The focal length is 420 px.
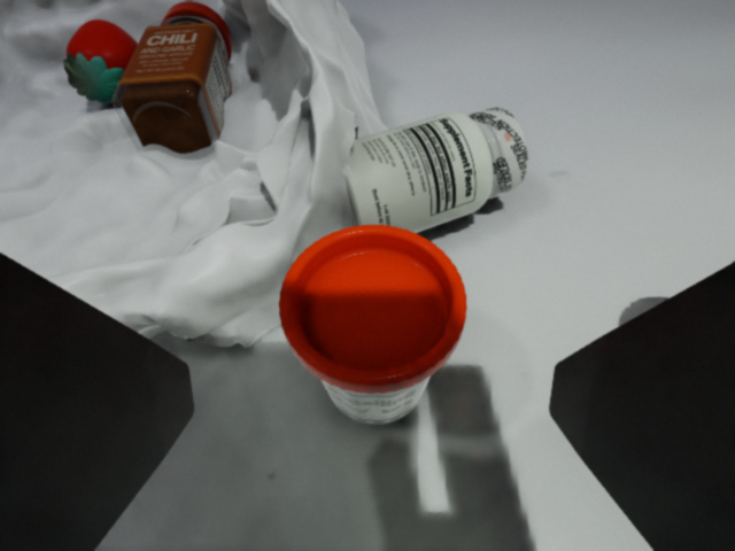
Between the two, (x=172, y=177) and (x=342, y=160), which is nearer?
(x=342, y=160)

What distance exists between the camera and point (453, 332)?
0.105 meters

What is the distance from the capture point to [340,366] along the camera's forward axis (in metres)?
0.101

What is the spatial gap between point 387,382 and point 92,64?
257 millimetres

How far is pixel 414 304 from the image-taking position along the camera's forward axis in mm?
119

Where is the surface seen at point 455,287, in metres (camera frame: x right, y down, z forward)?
(0.024, 0.003, 0.113)

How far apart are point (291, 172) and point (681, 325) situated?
0.457 feet

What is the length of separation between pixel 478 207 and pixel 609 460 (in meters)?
0.134

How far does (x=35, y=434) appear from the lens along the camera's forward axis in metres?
0.048

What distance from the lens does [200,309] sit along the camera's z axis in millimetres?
148

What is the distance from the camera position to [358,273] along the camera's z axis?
125mm

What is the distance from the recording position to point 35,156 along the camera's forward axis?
0.776ft

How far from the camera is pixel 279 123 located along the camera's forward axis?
0.179 meters

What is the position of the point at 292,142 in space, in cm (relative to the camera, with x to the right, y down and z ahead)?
(-2.9, -5.2, 16.2)

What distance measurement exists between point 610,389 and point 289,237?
111mm

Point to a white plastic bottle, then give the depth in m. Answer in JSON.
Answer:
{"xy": [445, 157], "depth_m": 0.166}

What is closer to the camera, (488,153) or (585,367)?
(585,367)

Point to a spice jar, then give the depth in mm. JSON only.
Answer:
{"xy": [159, 78], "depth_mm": 206}

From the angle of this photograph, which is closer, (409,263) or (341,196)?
(409,263)
